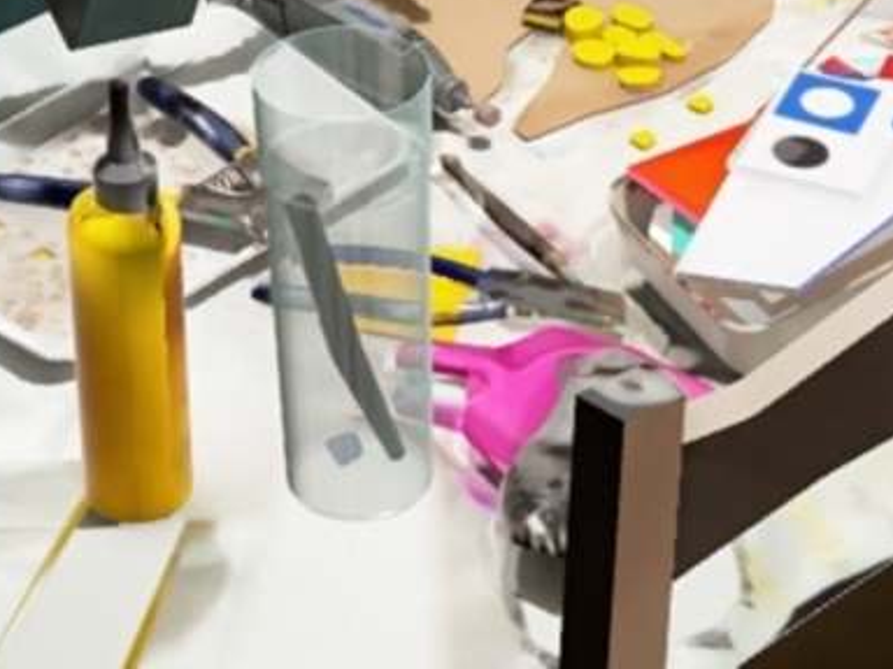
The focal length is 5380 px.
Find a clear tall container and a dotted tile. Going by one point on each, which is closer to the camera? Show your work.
Clear tall container: pixel (315, 121), depth ≈ 261.2 cm
Dotted tile: pixel (849, 152), depth ≈ 288.9 cm
Compare the depths: 261.2 < 288.9
Closer to the camera: clear tall container
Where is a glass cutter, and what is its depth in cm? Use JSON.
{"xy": [512, 231], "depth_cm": 295.4}
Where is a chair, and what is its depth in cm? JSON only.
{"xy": [624, 516], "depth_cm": 235.6}
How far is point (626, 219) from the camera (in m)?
2.900
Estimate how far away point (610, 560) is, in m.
2.366
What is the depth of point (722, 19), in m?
3.144
